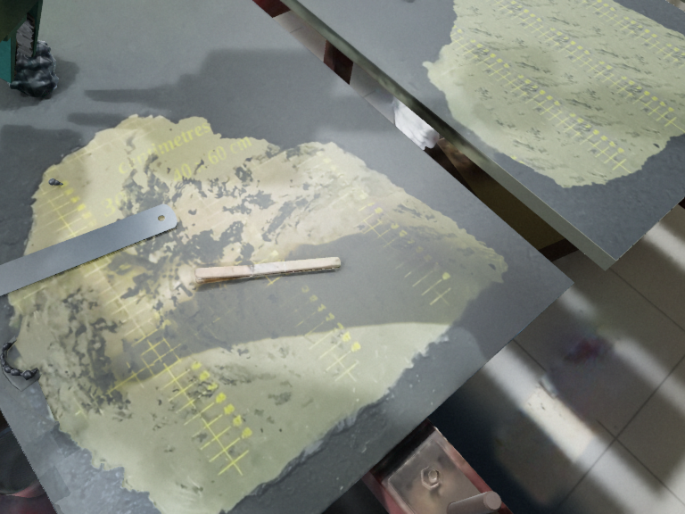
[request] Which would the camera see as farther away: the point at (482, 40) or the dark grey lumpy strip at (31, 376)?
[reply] The point at (482, 40) is further.
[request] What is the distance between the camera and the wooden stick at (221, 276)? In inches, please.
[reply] Approximately 15.7 inches.
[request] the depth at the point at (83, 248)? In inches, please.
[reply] Roughly 15.8 inches from the viewpoint.
